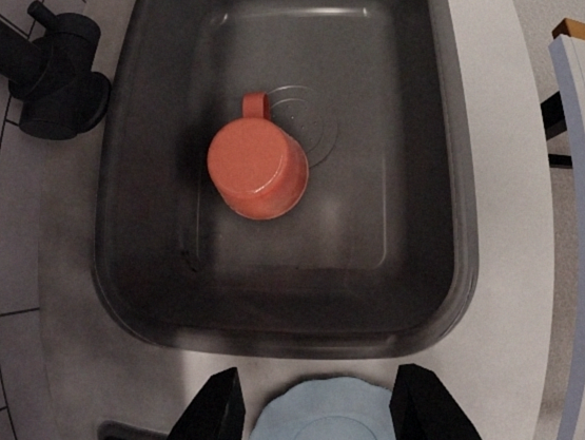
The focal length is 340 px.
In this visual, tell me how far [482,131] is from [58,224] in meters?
0.223

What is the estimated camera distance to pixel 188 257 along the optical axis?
0.689 ft

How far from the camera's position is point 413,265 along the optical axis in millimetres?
178

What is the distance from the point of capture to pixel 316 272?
203 millimetres

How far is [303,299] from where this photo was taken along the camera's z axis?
178mm

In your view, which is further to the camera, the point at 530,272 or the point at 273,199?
the point at 273,199

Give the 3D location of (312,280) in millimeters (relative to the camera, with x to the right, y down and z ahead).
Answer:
(12, 36, 201)

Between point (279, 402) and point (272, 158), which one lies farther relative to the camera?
point (272, 158)

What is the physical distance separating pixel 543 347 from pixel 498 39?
0.161 m

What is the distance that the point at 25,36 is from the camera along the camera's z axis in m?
0.130

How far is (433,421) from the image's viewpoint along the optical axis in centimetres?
7.6

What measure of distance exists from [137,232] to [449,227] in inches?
6.07

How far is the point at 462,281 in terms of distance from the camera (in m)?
0.130

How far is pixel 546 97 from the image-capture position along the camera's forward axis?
0.665 m

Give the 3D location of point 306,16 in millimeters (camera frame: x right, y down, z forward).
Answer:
(8, -147, 218)

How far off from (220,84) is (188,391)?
19.0 cm
